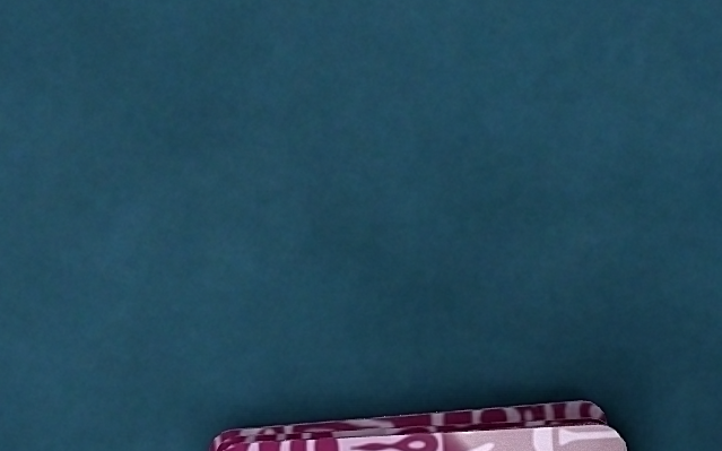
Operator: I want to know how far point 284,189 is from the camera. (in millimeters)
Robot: 212
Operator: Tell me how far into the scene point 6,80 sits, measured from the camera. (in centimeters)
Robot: 21.2
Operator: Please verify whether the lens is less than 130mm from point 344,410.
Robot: No
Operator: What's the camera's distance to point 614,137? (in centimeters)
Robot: 20.9
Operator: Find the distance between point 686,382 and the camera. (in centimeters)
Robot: 21.2
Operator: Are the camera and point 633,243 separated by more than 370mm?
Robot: No
